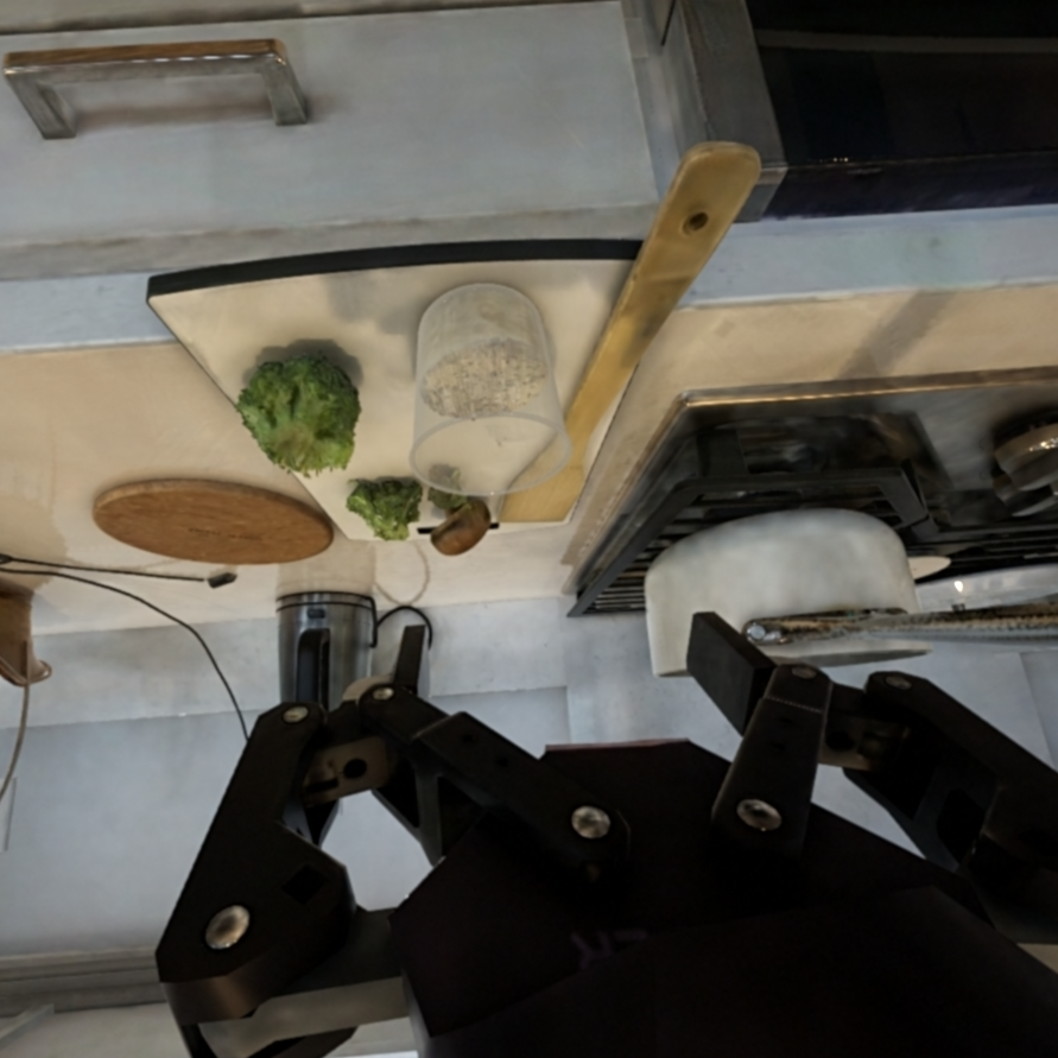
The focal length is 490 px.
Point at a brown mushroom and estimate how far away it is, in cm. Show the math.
Position in the image: (449, 540)
Edge pixels: (429, 539), (491, 517)
Span in pixels = sqrt((491 - 429)**2 + (539 - 517)**2) = 66 px
True span ~ 5.2 cm
Distance from the camera = focal length * true span / span in pixels = 490 * 5.2 / 66 = 38.6 cm
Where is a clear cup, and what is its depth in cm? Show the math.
Position in the image: (488, 327)
Edge pixels: (414, 407), (553, 373)
Span in pixels = sqrt((553 - 414)**2 + (407 - 373)**2) = 143 px
True span ~ 5.8 cm
Distance from the camera = focal length * true span / span in pixels = 490 * 5.8 / 143 = 19.9 cm
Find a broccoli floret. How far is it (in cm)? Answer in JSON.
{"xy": [298, 417], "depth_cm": 22.4}
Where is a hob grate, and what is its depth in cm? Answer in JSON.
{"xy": [901, 512], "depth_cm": 39.2}
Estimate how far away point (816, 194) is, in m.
0.28
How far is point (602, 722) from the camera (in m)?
0.80
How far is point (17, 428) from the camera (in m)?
0.28
